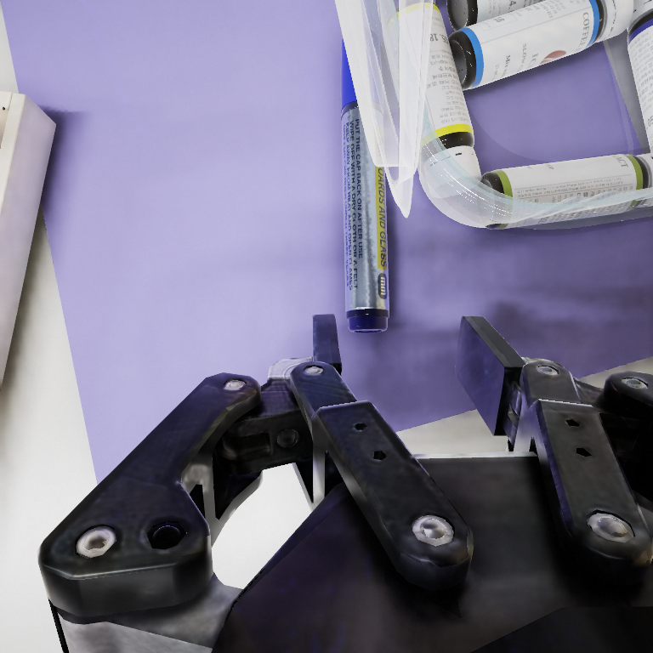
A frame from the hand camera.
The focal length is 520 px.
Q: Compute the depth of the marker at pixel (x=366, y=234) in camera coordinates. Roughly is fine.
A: Approx. 20 centimetres
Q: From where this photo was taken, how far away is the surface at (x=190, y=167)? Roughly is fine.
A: Approx. 22 centimetres
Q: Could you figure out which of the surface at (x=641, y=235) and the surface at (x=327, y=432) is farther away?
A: The surface at (x=641, y=235)
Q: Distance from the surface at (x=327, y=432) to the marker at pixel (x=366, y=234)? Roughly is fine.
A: Approx. 12 centimetres
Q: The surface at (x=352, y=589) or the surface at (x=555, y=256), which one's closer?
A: The surface at (x=352, y=589)
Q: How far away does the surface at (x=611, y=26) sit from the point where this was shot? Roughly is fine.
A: Approx. 22 centimetres
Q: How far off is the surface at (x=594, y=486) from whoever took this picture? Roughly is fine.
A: Approx. 8 centimetres
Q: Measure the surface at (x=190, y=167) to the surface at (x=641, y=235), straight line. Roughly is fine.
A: Approx. 20 centimetres
